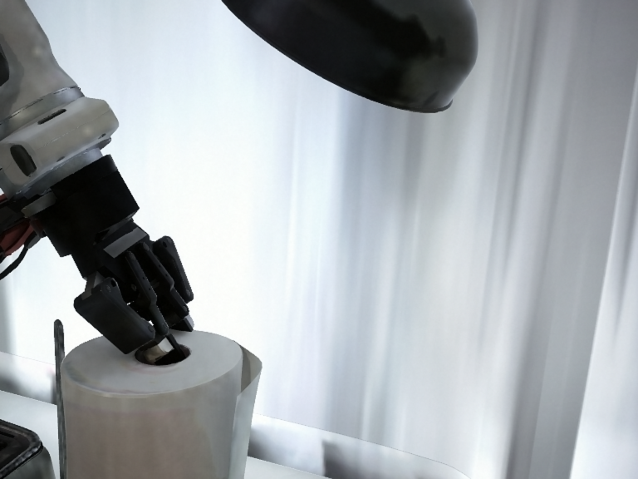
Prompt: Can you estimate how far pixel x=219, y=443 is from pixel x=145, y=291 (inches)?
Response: 4.8 inches

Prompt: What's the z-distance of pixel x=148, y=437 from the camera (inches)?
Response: 24.8 inches

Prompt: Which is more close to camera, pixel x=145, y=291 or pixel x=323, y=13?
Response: pixel x=323, y=13

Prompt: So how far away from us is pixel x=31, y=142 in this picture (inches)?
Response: 23.9 inches

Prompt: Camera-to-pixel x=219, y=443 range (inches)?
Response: 26.3 inches

